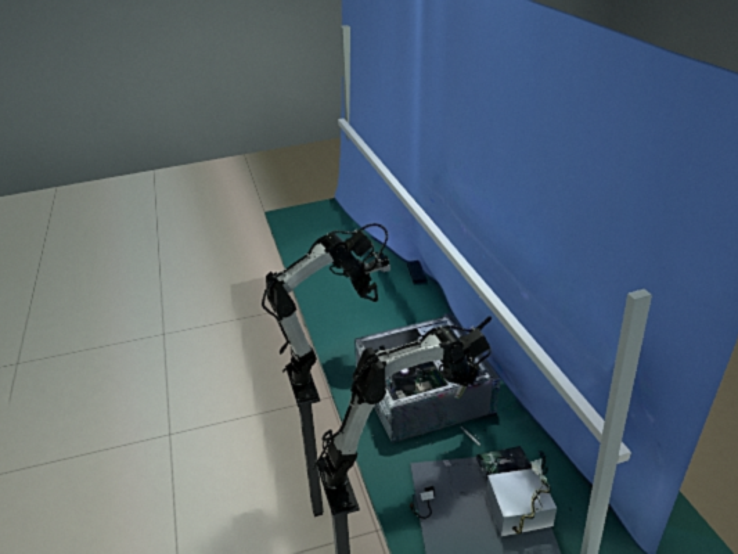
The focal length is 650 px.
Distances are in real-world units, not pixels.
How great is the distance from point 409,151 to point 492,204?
665 mm

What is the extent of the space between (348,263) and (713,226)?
111.1 cm

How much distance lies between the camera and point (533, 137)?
1.805 m

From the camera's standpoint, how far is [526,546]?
1.767 metres

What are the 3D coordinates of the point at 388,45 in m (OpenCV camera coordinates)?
(0.078, -0.931, 2.600)

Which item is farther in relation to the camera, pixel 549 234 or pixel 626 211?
pixel 549 234

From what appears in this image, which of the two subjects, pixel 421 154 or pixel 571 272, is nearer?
pixel 571 272

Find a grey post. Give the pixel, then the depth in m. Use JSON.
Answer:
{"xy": [612, 424], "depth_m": 1.379}

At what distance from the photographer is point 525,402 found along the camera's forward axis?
2.181 m

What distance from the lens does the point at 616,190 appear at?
153.1 centimetres

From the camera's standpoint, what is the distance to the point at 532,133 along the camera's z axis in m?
1.807

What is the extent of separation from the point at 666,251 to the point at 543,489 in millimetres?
775

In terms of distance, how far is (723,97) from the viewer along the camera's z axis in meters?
1.200

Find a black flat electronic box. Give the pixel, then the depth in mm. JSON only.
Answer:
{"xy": [521, 457], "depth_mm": 1987}

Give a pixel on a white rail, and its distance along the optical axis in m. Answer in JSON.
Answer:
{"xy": [551, 370], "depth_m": 1.674}

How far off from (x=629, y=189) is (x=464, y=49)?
847 millimetres

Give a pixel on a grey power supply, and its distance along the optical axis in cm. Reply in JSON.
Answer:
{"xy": [504, 507], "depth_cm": 177.1}

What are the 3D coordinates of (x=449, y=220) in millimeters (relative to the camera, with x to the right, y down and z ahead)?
(311, -217, 2511)

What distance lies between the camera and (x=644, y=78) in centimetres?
137.0

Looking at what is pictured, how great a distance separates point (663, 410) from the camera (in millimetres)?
1549

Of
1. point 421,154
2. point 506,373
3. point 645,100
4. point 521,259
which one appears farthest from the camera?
point 421,154
